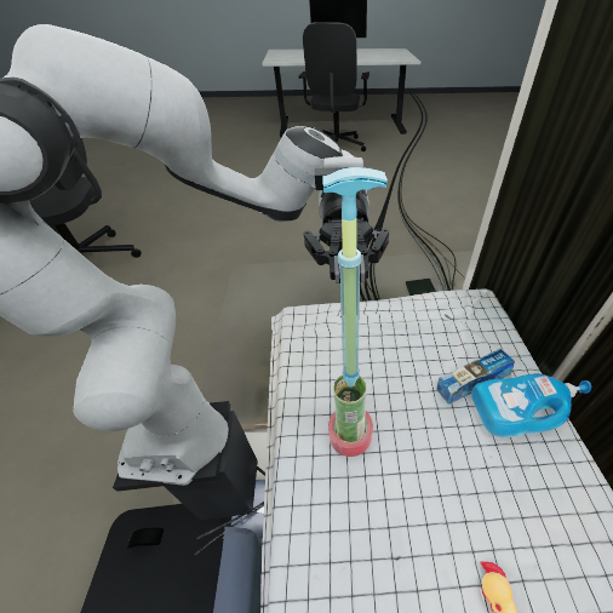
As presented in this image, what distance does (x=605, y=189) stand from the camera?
0.84m

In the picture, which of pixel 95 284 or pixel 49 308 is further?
pixel 95 284

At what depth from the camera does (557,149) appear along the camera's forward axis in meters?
0.92

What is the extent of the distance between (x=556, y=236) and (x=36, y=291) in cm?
131.8

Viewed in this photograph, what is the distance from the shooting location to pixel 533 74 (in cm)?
90.2

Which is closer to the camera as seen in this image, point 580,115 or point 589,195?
point 580,115

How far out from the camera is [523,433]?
2.404 feet

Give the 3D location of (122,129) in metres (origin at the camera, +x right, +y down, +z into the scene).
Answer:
(-0.203, -0.213, 0.432)

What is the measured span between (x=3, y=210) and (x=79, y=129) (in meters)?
0.12

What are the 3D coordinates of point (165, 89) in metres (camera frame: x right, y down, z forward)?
(-0.157, -0.263, 0.426)

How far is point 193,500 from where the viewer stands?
944 millimetres

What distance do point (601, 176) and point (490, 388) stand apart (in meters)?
0.70

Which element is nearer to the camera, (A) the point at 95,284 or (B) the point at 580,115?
(A) the point at 95,284

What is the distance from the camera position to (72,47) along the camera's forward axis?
1.248ft

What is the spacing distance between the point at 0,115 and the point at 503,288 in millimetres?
1515

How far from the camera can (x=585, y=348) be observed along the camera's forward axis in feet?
3.53

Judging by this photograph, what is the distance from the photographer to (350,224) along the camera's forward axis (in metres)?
0.40

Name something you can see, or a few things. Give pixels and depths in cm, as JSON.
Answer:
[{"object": "blue cookie package", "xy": [462, 385], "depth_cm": 81.4}, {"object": "blue tube toy", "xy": [359, 179], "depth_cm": 36.0}, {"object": "green chips can", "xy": [347, 428], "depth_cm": 73.6}]
